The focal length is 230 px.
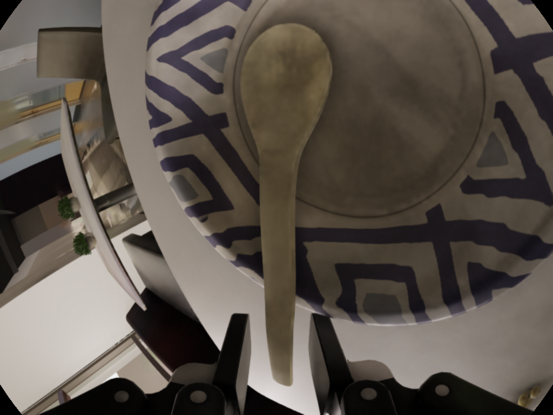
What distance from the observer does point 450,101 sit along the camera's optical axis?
0.167 feet

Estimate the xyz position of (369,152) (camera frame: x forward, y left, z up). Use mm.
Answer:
(74, -33, 20)

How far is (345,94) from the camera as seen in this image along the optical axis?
0.07 meters

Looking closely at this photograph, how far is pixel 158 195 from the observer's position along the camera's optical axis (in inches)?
7.24

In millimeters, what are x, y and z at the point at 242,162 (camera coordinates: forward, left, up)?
(97, 15, 19)

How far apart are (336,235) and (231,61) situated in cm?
8.5

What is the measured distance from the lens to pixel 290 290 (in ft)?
0.23

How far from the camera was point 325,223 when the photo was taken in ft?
0.28

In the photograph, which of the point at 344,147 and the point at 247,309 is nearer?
the point at 344,147

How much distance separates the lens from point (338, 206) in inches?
3.45

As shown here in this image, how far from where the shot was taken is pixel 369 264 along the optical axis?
6.7cm

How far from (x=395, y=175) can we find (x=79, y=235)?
1.10 metres

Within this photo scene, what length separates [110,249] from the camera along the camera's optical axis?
548mm

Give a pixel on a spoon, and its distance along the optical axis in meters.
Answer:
(270, 94), 0.079 meters

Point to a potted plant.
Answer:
(74, 205)

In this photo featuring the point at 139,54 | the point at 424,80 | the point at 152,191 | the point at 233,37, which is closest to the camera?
the point at 424,80

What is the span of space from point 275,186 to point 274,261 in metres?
0.02

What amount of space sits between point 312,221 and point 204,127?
60mm

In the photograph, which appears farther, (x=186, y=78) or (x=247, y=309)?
(x=247, y=309)
